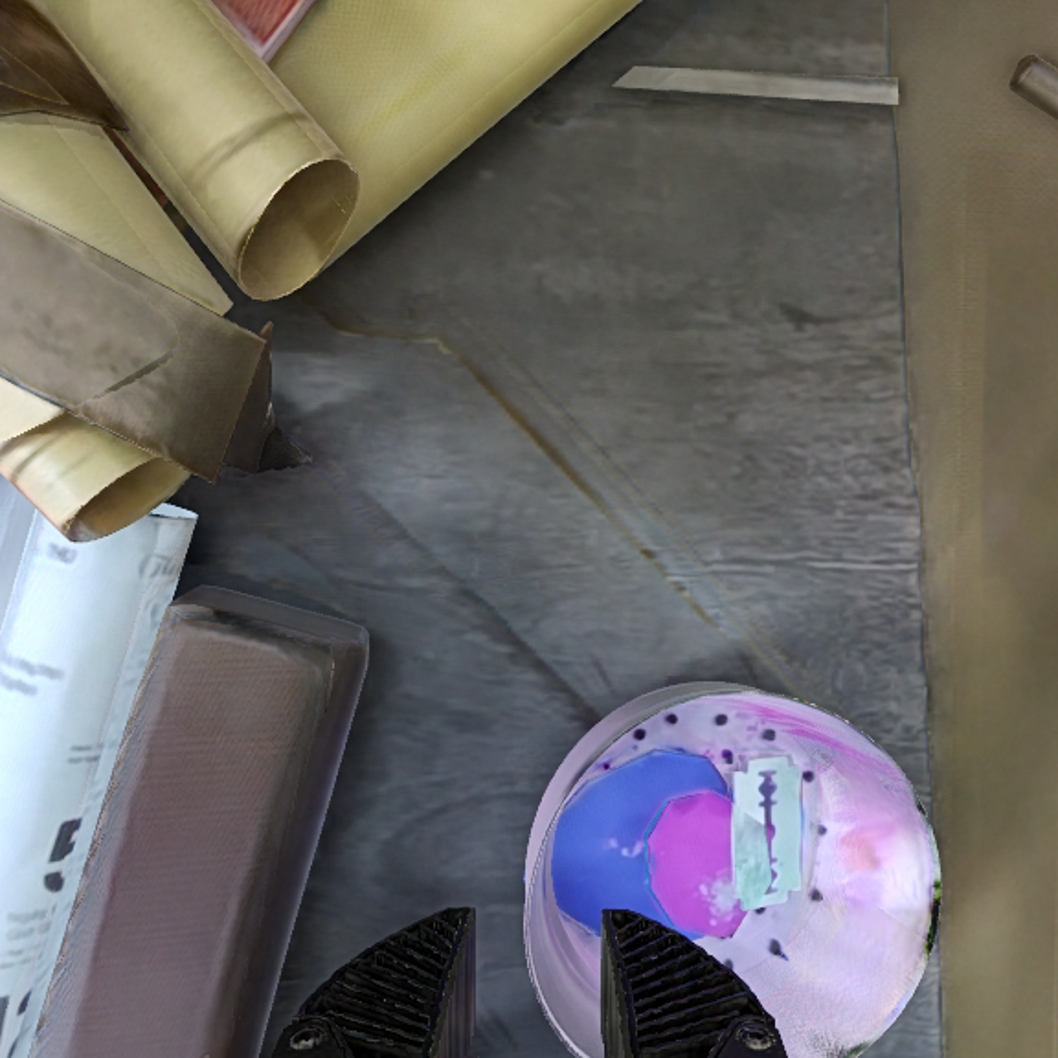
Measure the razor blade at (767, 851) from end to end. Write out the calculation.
Physical size: about 4.3 cm
Edges: (767, 757), (767, 905)
Apparent size = 905 - 757 = 148 px
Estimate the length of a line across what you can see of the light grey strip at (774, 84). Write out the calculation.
Physical size: about 8.1 cm
Edges: (621, 77), (897, 91)
Apparent size = sqrt((897 - 621)^2 + (91 - 77)^2) = 276 px
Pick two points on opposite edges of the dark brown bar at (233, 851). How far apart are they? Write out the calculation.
Physical size: about 4.8 cm
Edges: (99, 814), (308, 872)
Apparent size = sqrt((308 - 99)^2 + (872 - 814)^2) = 217 px
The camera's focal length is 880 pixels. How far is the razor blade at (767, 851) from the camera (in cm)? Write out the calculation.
Depth = focal length * physical size / apparent size = 880 * 4.3 / 148 = 25.6 cm
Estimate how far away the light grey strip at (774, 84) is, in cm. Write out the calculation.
Depth = focal length * physical size / apparent size = 880 * 8.1 / 276 = 25.8 cm
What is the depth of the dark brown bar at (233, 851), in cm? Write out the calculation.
Depth = focal length * physical size / apparent size = 880 * 4.8 / 217 = 19.5 cm
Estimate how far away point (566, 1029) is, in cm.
21.8
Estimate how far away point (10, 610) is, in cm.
19.2
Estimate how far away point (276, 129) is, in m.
0.160
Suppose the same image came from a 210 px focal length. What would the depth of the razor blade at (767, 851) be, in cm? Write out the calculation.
Depth = focal length * physical size / apparent size = 210 * 4.3 / 148 = 6.1 cm
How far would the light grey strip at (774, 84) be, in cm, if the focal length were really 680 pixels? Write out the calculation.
Depth = focal length * physical size / apparent size = 680 * 8.1 / 276 = 20.0 cm
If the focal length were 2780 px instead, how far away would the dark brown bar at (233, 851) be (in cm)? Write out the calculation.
Depth = focal length * physical size / apparent size = 2780 * 4.8 / 217 = 61.5 cm
